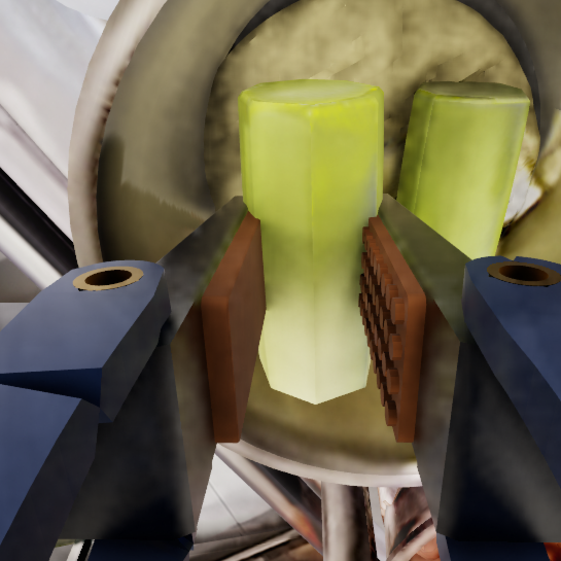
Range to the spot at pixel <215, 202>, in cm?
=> 15.2 centimetres
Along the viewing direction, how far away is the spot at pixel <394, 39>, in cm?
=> 12.3 centimetres
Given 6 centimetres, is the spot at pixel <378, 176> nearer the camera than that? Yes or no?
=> No
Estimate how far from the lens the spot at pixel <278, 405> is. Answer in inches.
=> 5.0 inches
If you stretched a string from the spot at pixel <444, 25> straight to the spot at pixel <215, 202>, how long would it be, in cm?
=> 8.3 centimetres
